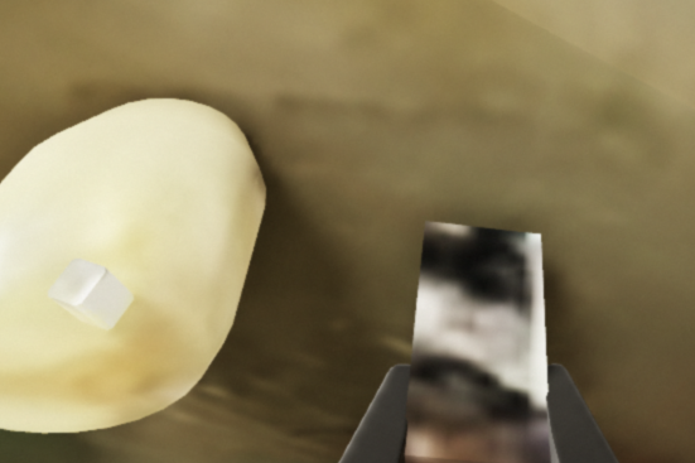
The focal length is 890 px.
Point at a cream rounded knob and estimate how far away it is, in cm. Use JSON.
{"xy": [129, 207], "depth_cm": 10.1}
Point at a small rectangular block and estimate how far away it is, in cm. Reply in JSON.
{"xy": [479, 380], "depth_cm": 11.2}
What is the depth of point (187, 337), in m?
0.101
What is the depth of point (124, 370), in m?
0.103
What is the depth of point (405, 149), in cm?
12.8
